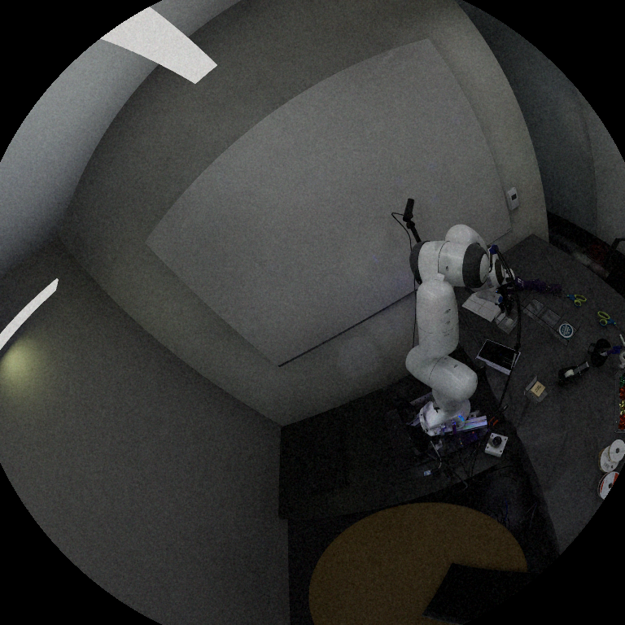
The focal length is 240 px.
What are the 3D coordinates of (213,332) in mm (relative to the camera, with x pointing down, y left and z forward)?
(131, 650, 1476)

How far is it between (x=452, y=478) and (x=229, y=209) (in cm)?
150.8

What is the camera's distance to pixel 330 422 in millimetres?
1215

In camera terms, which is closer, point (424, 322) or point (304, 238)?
point (424, 322)

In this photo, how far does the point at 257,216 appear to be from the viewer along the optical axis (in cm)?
105.6

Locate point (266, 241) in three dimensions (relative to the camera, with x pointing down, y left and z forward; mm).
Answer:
(-353, 228, 1135)

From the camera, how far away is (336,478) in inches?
36.58

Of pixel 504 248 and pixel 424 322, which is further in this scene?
pixel 504 248

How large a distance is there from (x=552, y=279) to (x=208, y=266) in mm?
1905

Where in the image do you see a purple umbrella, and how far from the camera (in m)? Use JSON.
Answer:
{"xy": [522, 286], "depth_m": 0.918}

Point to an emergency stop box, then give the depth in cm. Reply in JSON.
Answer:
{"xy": [493, 448], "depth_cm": 59.1}

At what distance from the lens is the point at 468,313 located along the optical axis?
1.113 m

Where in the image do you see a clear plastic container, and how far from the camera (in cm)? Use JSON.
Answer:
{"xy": [532, 399], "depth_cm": 59.4}

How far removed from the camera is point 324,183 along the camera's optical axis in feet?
3.201

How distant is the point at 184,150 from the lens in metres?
0.831

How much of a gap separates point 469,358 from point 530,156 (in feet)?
4.218

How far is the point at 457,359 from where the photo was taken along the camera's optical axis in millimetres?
996

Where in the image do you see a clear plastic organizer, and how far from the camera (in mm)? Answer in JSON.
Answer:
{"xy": [545, 310], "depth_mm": 778}

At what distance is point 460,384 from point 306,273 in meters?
0.923

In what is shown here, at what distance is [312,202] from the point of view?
1.028m

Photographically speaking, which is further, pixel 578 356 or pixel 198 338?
pixel 198 338
